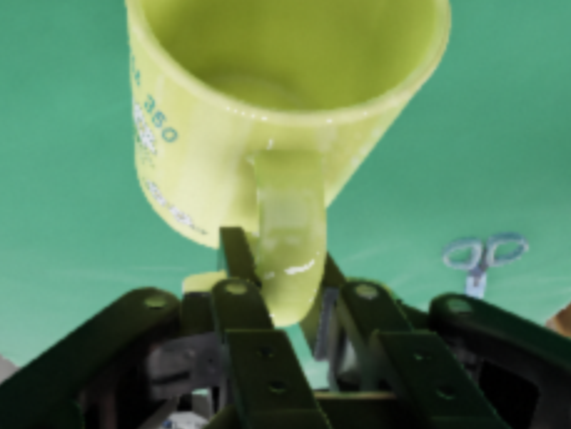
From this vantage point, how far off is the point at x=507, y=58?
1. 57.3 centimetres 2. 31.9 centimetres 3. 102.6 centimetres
2. 31.9 centimetres
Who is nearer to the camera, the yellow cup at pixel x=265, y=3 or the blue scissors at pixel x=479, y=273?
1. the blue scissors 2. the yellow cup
2. the yellow cup
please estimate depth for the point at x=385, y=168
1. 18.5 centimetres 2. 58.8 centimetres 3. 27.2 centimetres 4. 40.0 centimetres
4. 40.0 centimetres
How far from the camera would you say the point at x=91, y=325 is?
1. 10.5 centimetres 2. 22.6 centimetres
1. 10.5 centimetres
